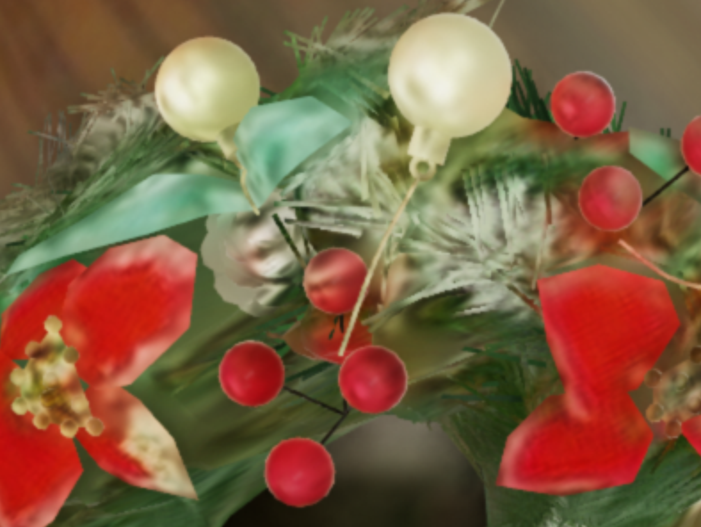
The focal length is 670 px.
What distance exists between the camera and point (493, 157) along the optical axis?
0.433ft

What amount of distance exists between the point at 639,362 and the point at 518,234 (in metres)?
0.04

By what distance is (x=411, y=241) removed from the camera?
13.4 centimetres

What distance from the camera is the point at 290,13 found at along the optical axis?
0.22 m

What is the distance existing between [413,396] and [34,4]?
211 millimetres

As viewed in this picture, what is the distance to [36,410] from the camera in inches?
5.61

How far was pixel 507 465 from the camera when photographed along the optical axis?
139 mm

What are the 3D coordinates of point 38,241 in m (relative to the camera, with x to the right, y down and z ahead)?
(-0.082, -0.005, 0.162)

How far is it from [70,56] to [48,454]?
157mm

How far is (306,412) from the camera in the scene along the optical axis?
0.18 m

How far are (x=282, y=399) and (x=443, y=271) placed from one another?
0.06 metres

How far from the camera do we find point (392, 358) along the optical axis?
0.13 meters

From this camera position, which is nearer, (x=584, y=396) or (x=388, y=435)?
(x=584, y=396)

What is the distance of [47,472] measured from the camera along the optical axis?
0.14 metres

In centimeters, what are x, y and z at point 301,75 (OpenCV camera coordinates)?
(-1.1, -4.3, 15.0)

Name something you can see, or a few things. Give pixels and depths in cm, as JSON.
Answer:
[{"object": "red flower", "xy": [625, 326], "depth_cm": 13.1}, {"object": "gold ornament ball", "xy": [221, 98], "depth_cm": 13.8}]
